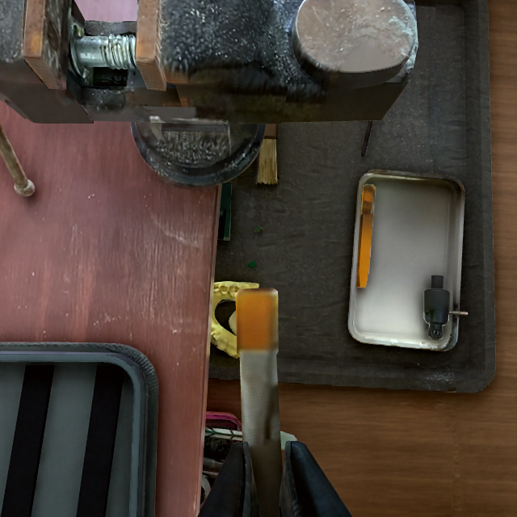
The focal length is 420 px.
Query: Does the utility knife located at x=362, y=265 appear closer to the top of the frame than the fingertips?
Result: yes
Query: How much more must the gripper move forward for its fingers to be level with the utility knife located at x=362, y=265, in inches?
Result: 10.4
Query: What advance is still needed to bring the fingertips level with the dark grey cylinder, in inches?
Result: 9.4
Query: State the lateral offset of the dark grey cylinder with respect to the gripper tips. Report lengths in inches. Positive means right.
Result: +6.0
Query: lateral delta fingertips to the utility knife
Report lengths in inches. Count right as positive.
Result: +3.8
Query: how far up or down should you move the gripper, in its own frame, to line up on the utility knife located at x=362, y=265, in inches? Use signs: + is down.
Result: +2.1
